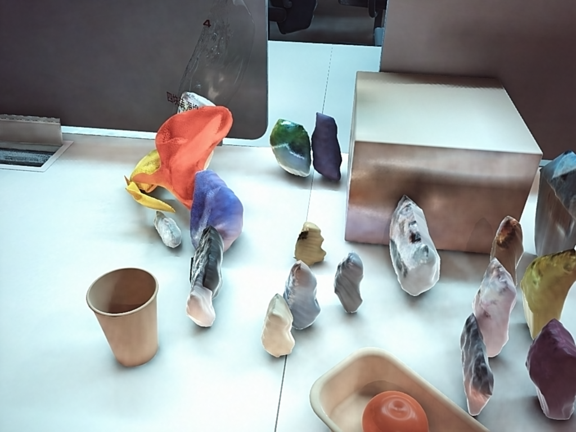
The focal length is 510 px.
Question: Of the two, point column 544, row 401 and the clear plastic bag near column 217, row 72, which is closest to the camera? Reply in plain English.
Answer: Point column 544, row 401, it seems.

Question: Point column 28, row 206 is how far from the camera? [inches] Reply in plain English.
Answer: 34.2 inches, roughly.

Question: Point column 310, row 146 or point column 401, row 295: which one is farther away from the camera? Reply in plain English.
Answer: It would be point column 310, row 146.

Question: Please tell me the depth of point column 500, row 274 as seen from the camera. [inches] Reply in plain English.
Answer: I'd estimate 21.5 inches.

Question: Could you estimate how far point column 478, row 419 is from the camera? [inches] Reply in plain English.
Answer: Roughly 22.0 inches from the viewpoint.

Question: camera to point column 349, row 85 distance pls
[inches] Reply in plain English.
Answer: Its depth is about 52.6 inches.

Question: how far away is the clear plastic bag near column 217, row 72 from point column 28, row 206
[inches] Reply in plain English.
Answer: Around 15.4 inches, point to point.

